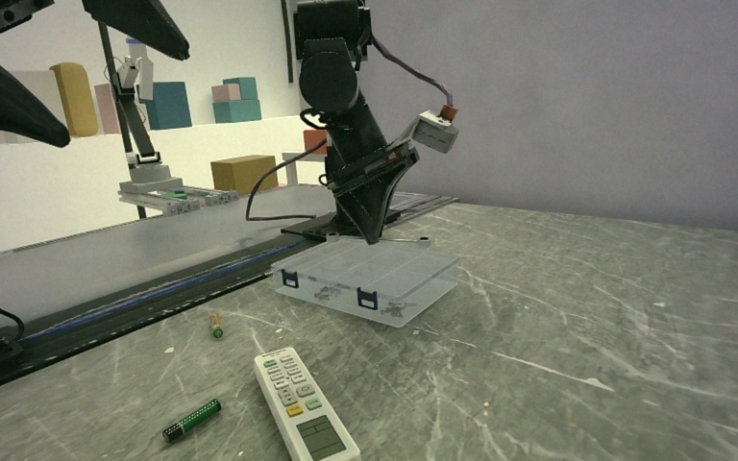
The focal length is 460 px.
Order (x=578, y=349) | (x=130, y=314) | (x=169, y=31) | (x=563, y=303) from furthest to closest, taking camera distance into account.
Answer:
(x=130, y=314), (x=563, y=303), (x=578, y=349), (x=169, y=31)

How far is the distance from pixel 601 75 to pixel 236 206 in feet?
2.67

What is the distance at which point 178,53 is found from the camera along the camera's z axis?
0.27 meters

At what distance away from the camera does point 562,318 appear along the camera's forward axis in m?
0.46

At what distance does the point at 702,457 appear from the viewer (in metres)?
0.28

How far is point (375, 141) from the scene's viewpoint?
0.52m

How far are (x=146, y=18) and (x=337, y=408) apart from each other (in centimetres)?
29.3

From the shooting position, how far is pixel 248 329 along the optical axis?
0.48m

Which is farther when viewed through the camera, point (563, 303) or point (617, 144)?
point (617, 144)

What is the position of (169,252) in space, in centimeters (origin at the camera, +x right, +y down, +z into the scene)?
(-33.6, 3.6, 77.1)

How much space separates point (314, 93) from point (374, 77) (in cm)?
68.1

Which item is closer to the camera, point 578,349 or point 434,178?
point 578,349

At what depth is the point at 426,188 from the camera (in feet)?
3.51

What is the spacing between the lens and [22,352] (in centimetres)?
44.4

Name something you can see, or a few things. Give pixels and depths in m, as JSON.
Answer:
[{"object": "clear plastic box", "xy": [341, 265], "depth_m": 0.546}, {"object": "green battery", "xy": [202, 411], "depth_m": 0.342}, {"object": "white remote control", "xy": [304, 398], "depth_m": 0.333}]

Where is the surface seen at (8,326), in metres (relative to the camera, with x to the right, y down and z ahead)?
(-0.411, 0.109, 0.521)

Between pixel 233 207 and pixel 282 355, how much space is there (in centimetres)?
77.1

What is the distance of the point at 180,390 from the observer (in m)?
0.39
